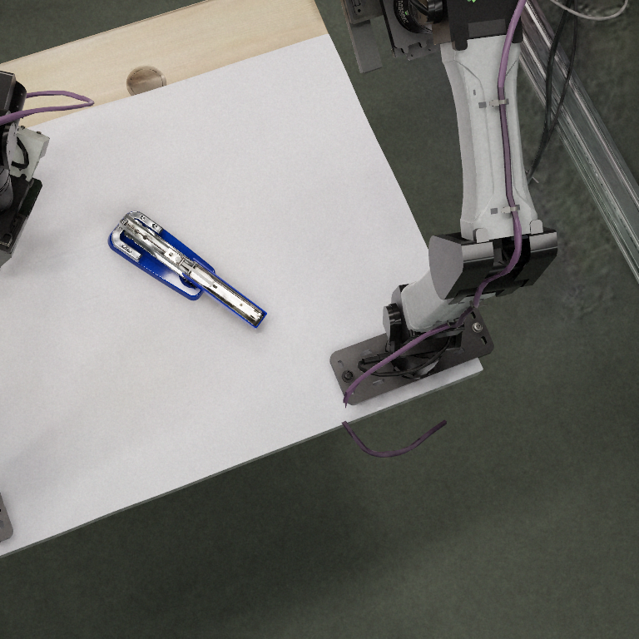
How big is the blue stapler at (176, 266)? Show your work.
Actual size ~ 21.2 cm
Edges: (117, 224), (258, 325)
Size in pixels = sqrt((258 - 117)**2 + (325 - 224)**2) = 173 px
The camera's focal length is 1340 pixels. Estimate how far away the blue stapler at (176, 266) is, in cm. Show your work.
Depth = focal length * actual size / size in pixels = 1340 * 21.2 / 173 = 164.2 cm
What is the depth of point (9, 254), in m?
1.54
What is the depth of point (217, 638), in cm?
217.5
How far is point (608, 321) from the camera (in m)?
2.41
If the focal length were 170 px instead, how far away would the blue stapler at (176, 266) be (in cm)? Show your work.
Depth = focal length * actual size / size in pixels = 170 * 21.2 / 173 = 20.8 cm
